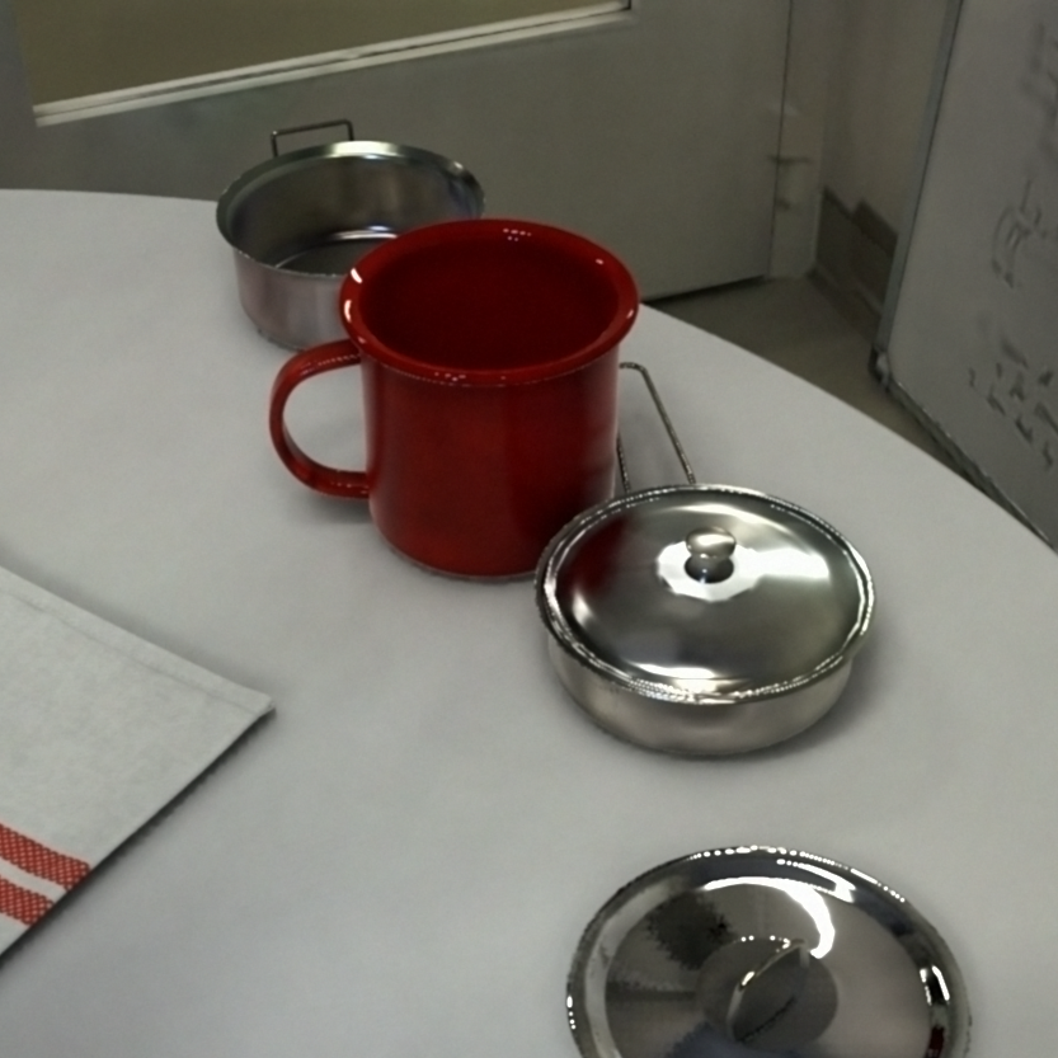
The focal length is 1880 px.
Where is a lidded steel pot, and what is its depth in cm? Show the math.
Pixel: (791, 622)
Edge pixels: (542, 577), (874, 612)
Span in pixels = sqrt((874 - 542)**2 + (612 - 577)**2) = 334 px
True span ~ 9.6 cm
Depth = focal length * true span / span in pixels = 1880 * 9.6 / 334 = 54.0 cm
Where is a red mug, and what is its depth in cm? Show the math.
Pixel: (516, 409)
Edge pixels: (378, 530), (584, 236)
Span in pixels = sqrt((584 - 378)**2 + (530 - 236)**2) = 359 px
True span ~ 11.2 cm
Depth = focal length * true span / span in pixels = 1880 * 11.2 / 359 = 58.7 cm
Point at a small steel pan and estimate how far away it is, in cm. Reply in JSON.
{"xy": [634, 725], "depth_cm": 52.9}
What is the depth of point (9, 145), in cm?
169.6
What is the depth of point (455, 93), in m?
1.826
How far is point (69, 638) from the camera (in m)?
0.570
